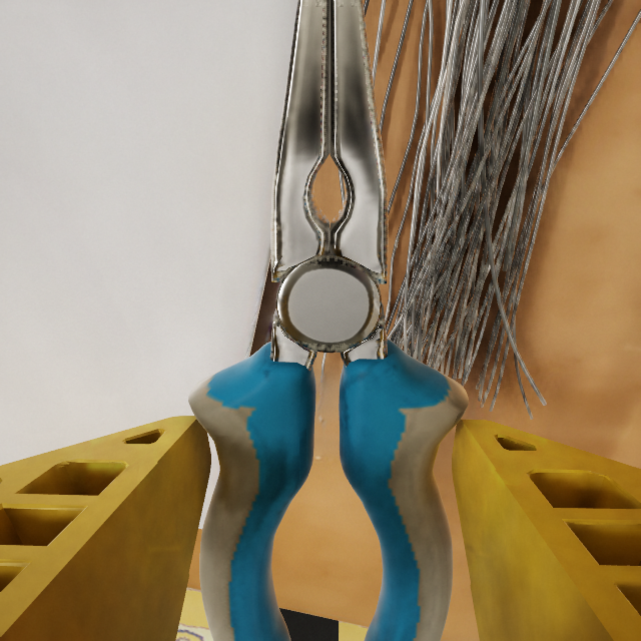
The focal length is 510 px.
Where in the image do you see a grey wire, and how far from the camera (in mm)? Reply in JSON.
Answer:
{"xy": [532, 128], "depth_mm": 111}

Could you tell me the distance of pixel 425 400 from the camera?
0.086m

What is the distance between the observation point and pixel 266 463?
0.300 feet

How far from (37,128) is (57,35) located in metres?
0.021

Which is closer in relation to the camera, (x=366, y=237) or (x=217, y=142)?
(x=366, y=237)

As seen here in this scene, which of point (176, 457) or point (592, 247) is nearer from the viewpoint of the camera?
point (176, 457)

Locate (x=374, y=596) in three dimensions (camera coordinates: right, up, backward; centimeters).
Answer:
(2.2, -11.3, -20.8)

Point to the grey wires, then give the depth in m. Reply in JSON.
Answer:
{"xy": [486, 211], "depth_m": 0.119}

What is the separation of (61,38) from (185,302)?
0.217ft

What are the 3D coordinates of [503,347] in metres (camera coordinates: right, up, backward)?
(0.053, -0.008, -0.148)

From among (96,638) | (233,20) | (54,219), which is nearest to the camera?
(96,638)

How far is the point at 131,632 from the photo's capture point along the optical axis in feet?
0.228

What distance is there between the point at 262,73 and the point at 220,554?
0.102 m

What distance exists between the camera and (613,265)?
0.134m

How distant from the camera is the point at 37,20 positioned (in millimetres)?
108

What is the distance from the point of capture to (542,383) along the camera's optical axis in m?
0.153

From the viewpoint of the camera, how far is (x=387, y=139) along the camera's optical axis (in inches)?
4.80

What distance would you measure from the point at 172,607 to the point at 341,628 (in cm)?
71.3

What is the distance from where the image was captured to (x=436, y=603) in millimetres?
106
